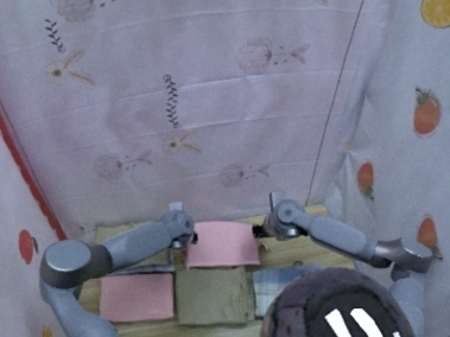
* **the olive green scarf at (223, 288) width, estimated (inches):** 10
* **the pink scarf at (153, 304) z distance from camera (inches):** 45
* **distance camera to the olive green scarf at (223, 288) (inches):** 46
